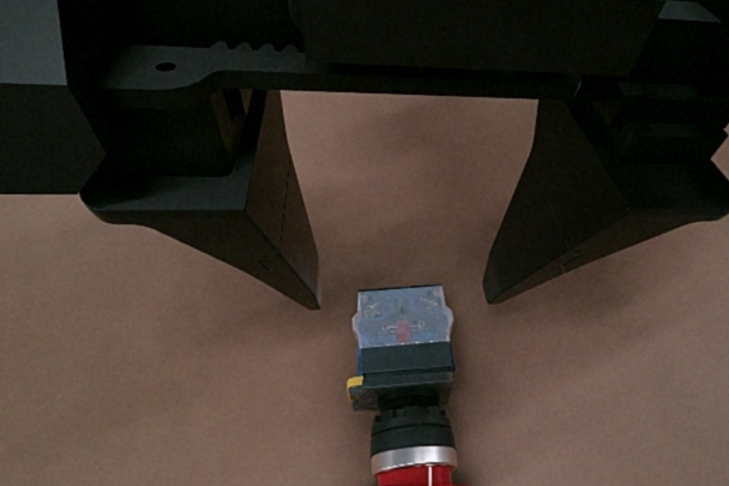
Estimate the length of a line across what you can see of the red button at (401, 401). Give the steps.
True size ≈ 3.7 cm
Edge pixels: (352, 406), (449, 398)
Size in pixels = sqrt((449 - 352)^2 + (406 - 398)^2) = 97 px
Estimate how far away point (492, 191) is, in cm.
22.2
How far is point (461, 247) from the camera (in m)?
0.206
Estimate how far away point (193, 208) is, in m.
0.074
